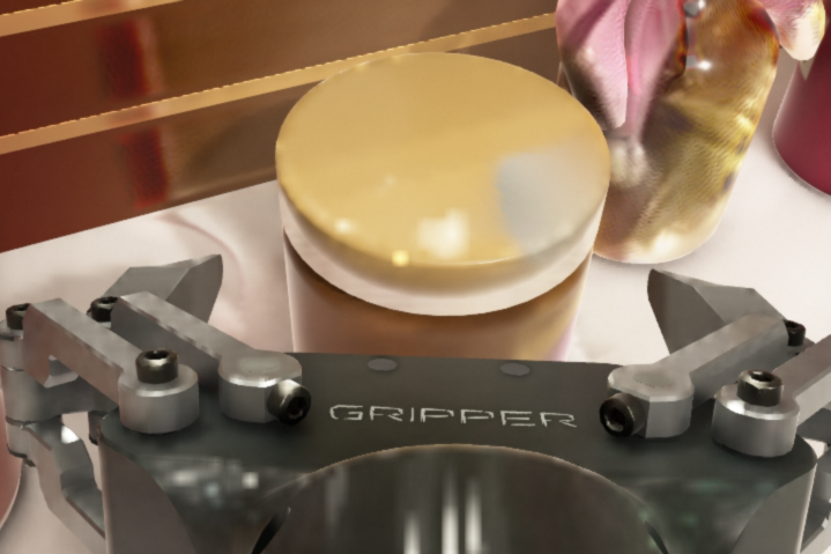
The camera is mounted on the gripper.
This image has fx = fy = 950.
| gripper translation to the point at <752, 59> | right by 8.2 centimetres / up by 4.5 centimetres / forward by 2.7 centimetres |
| fingertip distance (the point at <825, 75>) | 15.1 centimetres |
